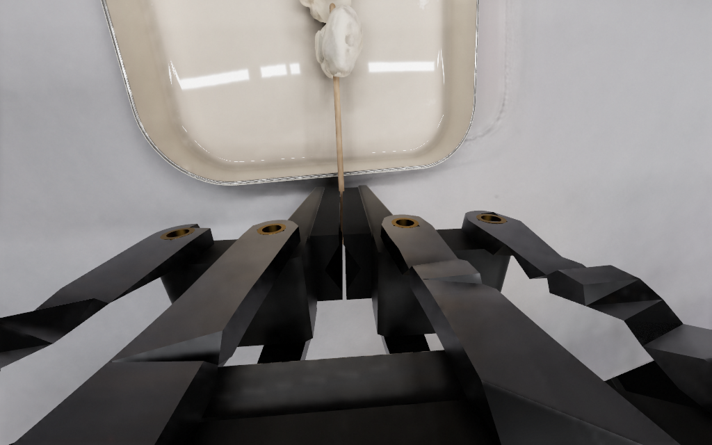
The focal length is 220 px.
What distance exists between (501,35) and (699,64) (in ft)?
0.586

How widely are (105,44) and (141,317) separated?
0.127 meters

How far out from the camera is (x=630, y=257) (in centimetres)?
19.3

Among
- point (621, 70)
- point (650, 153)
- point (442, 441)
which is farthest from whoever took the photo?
point (650, 153)

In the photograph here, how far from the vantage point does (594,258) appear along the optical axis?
183 mm

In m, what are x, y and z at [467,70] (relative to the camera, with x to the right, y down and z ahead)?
(0.057, -0.077, 0.112)

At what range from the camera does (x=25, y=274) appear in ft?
0.332

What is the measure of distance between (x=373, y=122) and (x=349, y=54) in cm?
3.7

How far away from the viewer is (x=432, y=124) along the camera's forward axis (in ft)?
0.416

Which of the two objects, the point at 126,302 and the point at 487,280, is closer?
the point at 487,280

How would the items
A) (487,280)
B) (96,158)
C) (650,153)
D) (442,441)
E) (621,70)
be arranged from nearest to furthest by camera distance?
(442,441) < (487,280) < (96,158) < (621,70) < (650,153)

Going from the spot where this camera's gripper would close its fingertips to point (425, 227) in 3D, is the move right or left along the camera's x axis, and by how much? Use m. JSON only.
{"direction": "right", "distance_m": 0.021}

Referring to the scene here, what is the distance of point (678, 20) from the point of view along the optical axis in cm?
15.4

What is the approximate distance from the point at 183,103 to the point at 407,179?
11.7cm

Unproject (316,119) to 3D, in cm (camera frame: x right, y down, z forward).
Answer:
(-2.0, -5.3, 11.2)

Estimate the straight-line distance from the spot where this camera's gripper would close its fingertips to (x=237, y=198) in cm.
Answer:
5.6

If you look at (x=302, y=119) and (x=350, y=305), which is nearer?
(x=302, y=119)

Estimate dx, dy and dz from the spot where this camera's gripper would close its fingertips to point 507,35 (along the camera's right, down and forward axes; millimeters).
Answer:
(96, -103, 20)

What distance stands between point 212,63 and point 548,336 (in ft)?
0.459

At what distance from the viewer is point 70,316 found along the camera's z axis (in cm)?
2.7

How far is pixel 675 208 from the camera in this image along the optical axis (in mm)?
194

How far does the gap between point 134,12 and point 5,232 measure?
0.110 metres

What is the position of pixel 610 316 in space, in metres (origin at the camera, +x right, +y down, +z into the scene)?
(0.237, 0.088, 0.204)

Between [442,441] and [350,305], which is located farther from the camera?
[350,305]

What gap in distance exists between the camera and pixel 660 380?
0.871 m

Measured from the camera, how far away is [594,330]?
0.667 feet

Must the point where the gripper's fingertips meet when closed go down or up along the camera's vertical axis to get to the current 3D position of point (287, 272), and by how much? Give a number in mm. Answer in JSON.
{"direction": "down", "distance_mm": 17}
